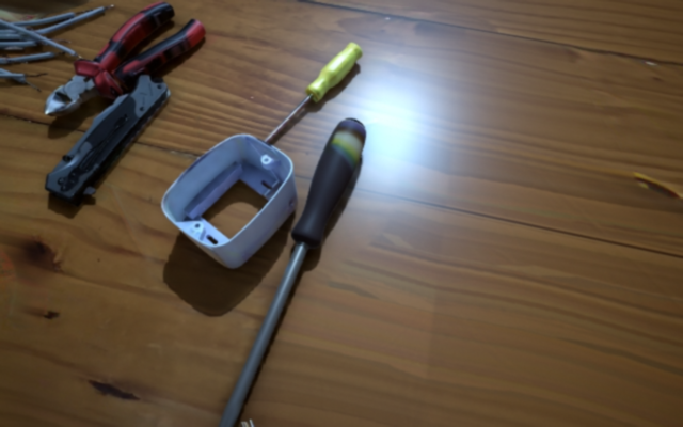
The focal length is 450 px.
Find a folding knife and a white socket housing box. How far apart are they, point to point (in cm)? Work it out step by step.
Folding knife: at (144, 98), depth ≈ 39.0 cm
White socket housing box: at (251, 164), depth ≈ 36.8 cm
Offset across the image ≈ 11.3 cm
Depth offset = 39.0 - 36.8 = 2.2 cm
Straight-line distance = √(offset across the image² + depth offset²) = √(11.3² + 2.2²) = 11.5 cm
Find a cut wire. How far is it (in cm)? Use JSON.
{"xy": [22, 25], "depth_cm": 43.8}
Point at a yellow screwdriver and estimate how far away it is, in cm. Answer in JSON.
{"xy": [333, 77], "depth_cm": 39.7}
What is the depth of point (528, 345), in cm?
30.9
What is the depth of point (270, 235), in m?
0.339
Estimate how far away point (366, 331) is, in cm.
31.2
